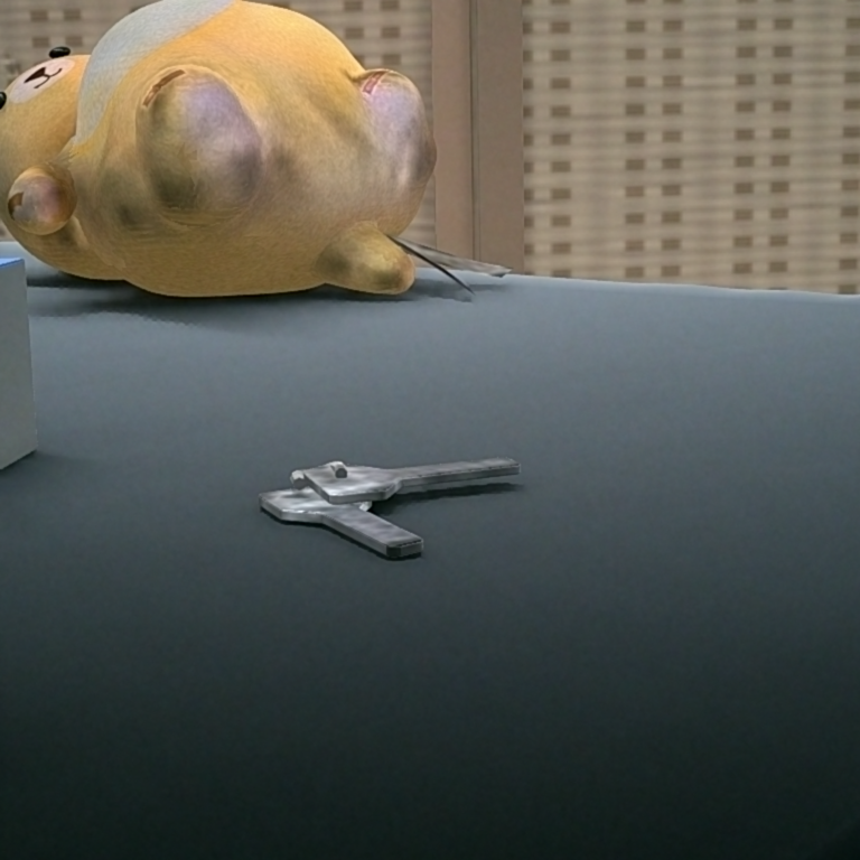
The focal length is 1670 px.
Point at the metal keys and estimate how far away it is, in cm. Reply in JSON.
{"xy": [353, 488], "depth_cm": 29.8}
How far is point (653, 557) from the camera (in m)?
0.269
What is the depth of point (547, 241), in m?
1.056
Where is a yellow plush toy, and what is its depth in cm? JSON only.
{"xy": [241, 150], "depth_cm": 54.2}
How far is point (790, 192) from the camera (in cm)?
107.6
